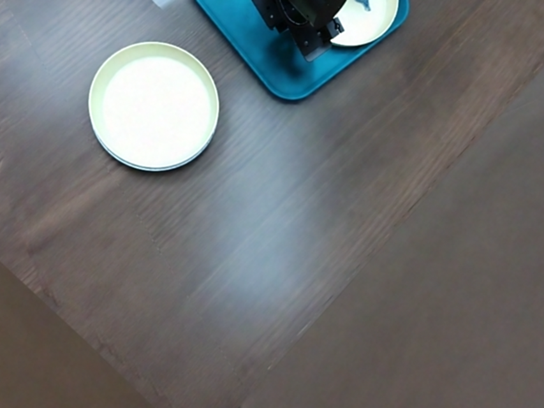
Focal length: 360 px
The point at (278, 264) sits 56.2 centimeters from the camera.
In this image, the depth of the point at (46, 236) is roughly 52.1 centimeters.
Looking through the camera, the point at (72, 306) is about 51.7 centimeters away.
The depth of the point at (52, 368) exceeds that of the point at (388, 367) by 7.8 centimeters.
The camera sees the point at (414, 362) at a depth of 31.0 centimeters.
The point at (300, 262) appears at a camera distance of 56.7 centimeters.
